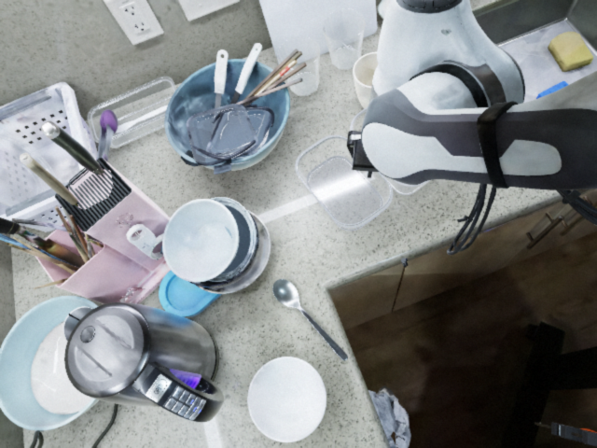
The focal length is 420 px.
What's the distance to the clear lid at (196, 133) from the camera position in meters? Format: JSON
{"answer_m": 0.85}
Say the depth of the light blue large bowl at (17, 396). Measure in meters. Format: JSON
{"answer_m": 0.73}
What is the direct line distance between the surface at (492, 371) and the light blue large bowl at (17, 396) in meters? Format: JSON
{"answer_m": 1.39}
